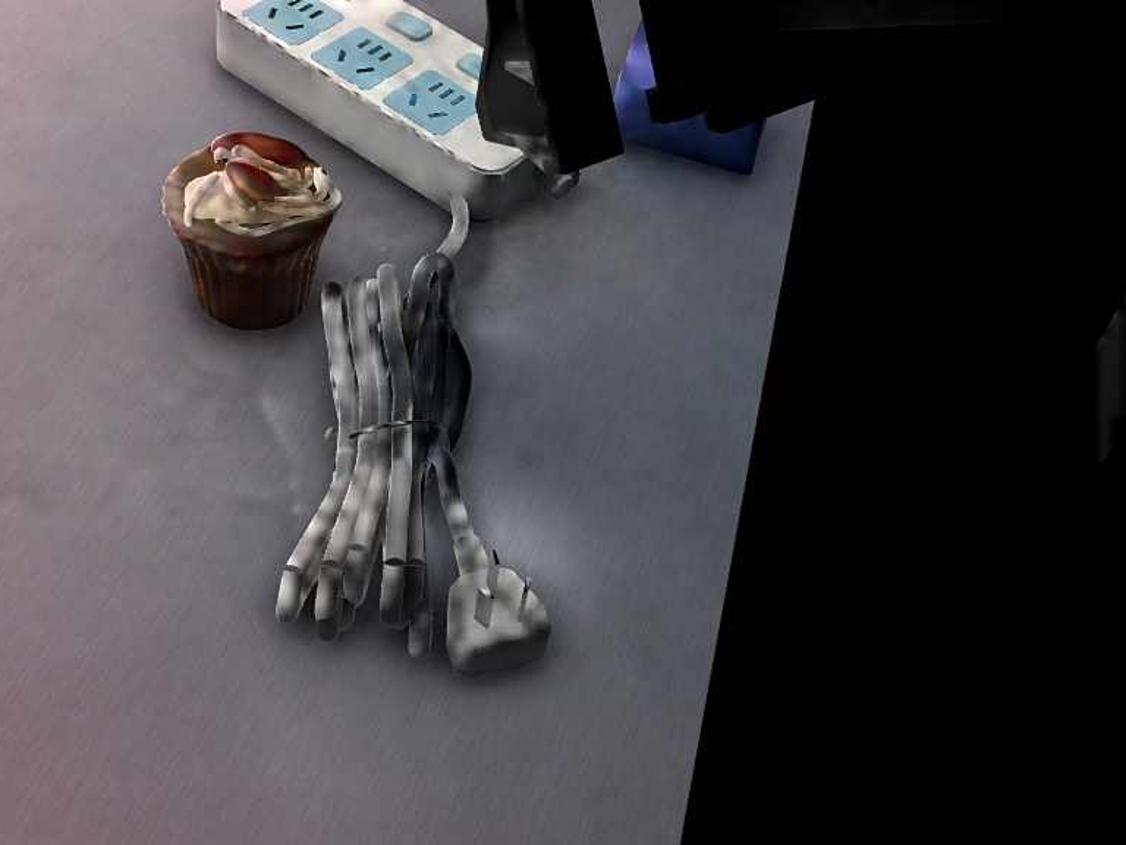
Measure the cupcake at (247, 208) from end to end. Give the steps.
Actual size ≈ 7.6 cm
Endpoints: (211, 317), (272, 136)
Size in pixels = √((272 - 211)² + (317 - 136)²) = 191 px
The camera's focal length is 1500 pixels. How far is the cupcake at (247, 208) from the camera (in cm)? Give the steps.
Distance = focal length · actual size / size in pixels = 1500 · 7.6 / 191 = 59.7 cm
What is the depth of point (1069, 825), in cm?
110.4
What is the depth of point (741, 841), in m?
1.074
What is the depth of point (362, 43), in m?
0.682
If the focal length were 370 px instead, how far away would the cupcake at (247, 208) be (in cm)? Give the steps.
Distance = focal length · actual size / size in pixels = 370 · 7.6 / 191 = 14.7 cm
